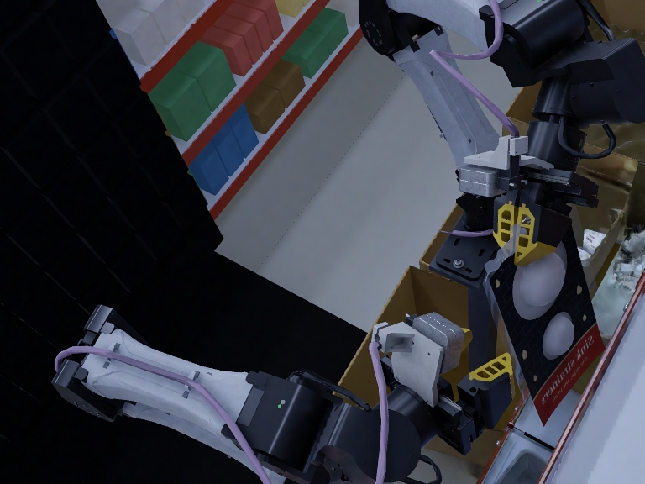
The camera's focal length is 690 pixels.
- So how far away from us is the spot at pixel column 431, row 286 in this picture in centimeters?
- Approx. 178.1 centimeters.
- From the camera's point of view, is the spot at pixel column 144, row 354 more than 27 centimeters away? Reply YES or NO.
- YES.
- Tell me the distance from the viewpoint to the spot at pixel column 455, row 123. I need it in centimeters.
- Approx. 90.7 centimeters.
- How far does the camera sit from the spot at pixel column 35, row 309 in centimeters?
- Approx. 177.4 centimeters.
- How far is the spot at pixel column 527, row 245 to the spot at pixel column 144, row 354 in centimeters?
- Approx. 39.3 centimeters.
- How much distance separates the camera from the spot at pixel column 527, row 245 in centimeters?
- Approx. 69.3 centimeters.
- From where this photo was taken, how far away is the spot at pixel column 205, row 371 in centimeters?
- Approx. 65.6 centimeters.
